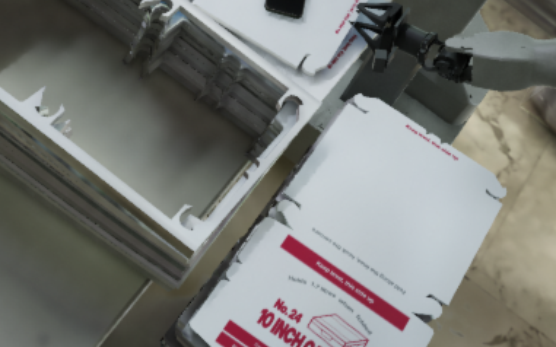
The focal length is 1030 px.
For this image, determine the depth of the spot at pixel (231, 112). 1.99 m or so.
how far the spot at pixel (367, 185) from the spot at pixel (240, 187) roughly 0.25 m
Please verify whether the lens is less than 1 m from the spot at pixel (206, 61). No.
Let me know the depth of the spot at pixel (240, 187). About 1.73 m from the camera.
is the spot at pixel (367, 185) closer than 1 m to the camera No.
Could you tell me how far apart the spot at pixel (518, 82) and the spot at pixel (231, 112) really are? Close to 0.57 m.
The spot at pixel (226, 15) — depth? The camera is 2.05 m from the spot at pixel (226, 15).
